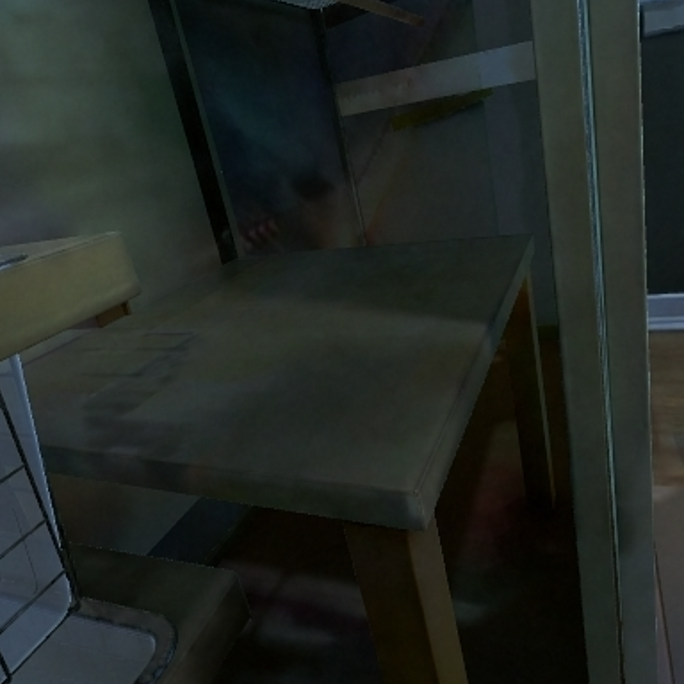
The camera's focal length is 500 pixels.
**Question:** what depth is pixel <426, 303> at
Tell me briefly.
**Answer:** Looks like 0.568 m.

**Question:** From where the camera sits, does the sliding closet door at <611, 20> lie nearer than the side table at <187, 387>? True or false?
**Answer:** true

**Question:** Between pixel <339, 640> and the side table at <187, 387>, how far is it? Tell me briefly.
**Answer:** Best guess: 0.518 m.

**Question:** Guess how far pixel <301, 29> is from the lens. Tell me briefly.
**Answer:** Roughly 1.233 m.

**Question:** Pick the farther one: pixel <264, 401> or pixel <227, 56>. Tell me briefly.
**Answer:** The farther one is pixel <227, 56>.

**Question:** For pixel <508, 412> and pixel <339, 640>, which is farther from the camera? Tell me briefly.
**Answer:** pixel <508, 412>

**Question:** please estimate depth for pixel <348, 84>
Tell me briefly.
**Answer:** Roughly 1.357 m from the viewpoint.

**Question:** Could you tell me how far apart the sliding closet door at <611, 20> and pixel <348, 84> really are? Tell me briefly.
**Answer:** It comes to 1.173 m.

